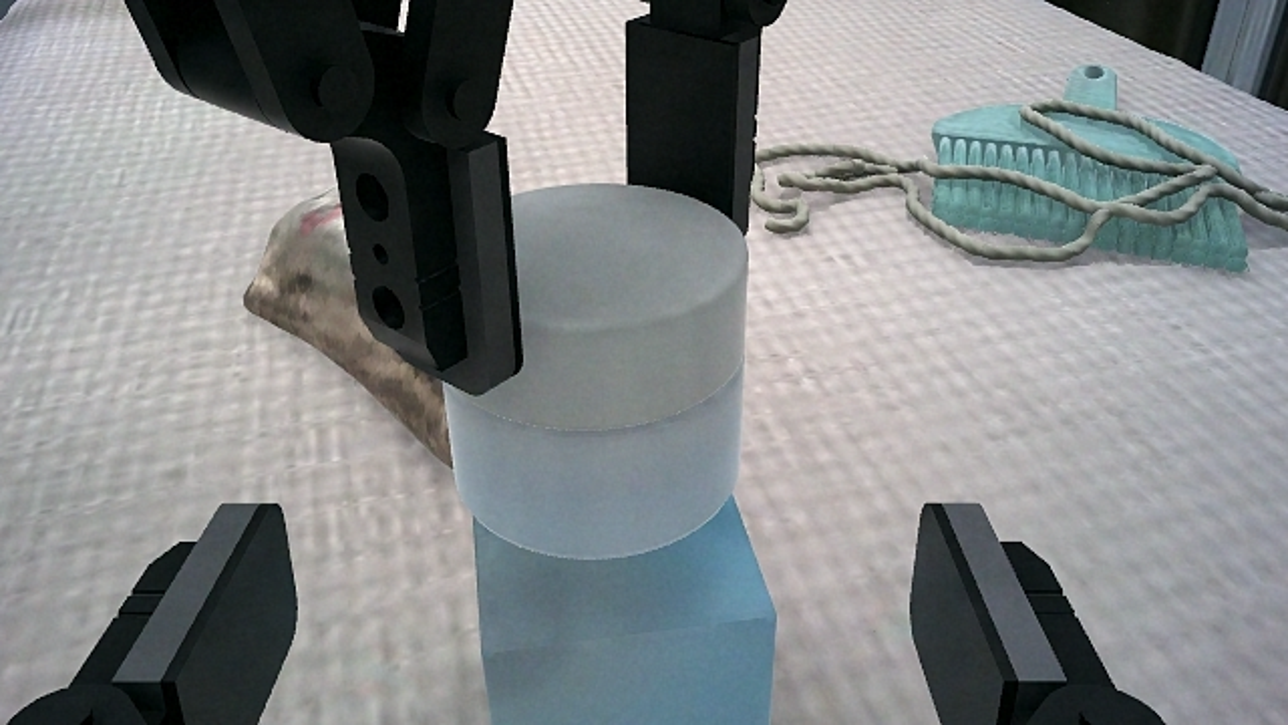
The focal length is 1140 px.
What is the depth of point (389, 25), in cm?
14.7
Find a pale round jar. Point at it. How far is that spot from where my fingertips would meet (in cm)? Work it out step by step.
Where the fingertips would meet: at (604, 534), depth ≈ 16.1 cm
Pale round jar: at (638, 512), depth ≈ 17.8 cm
Forward = object depth - fingertip depth = 17.8 - 16.1 = 1.7 cm
Right of the fingertips ≈ 0.5 cm
Down from the fingertips ≈ -0.1 cm
Total distance = √(forward² + right² + down²) = √(1.7² + 0.5² + (-0.1)²) = 1.8 cm
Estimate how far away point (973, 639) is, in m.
0.129
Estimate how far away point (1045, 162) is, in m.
0.470
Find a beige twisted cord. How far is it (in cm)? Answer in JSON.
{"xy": [1254, 202], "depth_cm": 41.7}
